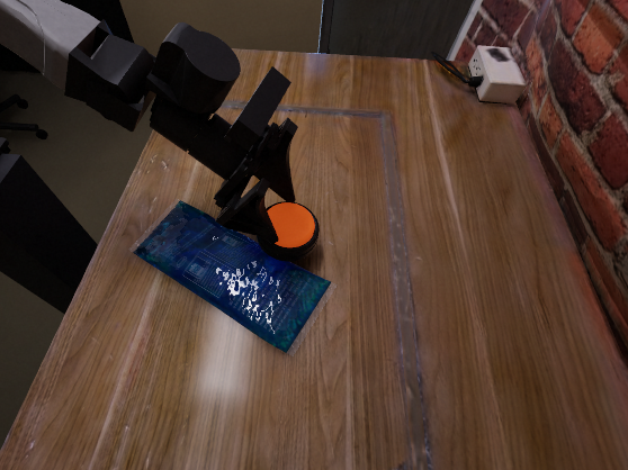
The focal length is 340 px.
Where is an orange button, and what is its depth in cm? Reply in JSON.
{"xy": [286, 223], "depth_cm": 46.9}
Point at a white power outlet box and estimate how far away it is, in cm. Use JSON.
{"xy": [492, 71], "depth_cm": 69.0}
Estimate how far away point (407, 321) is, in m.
0.46
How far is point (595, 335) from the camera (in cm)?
44.5
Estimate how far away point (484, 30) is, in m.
0.89
